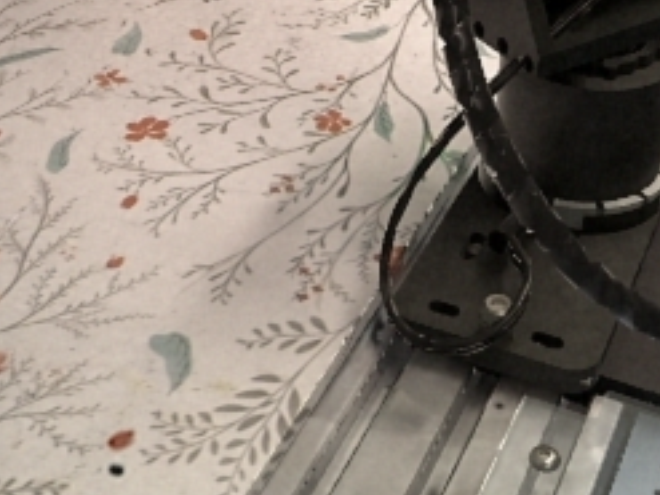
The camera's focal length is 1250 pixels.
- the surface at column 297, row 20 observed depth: 598 mm
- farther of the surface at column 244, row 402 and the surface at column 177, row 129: The surface at column 177, row 129
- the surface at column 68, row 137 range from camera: 516 mm
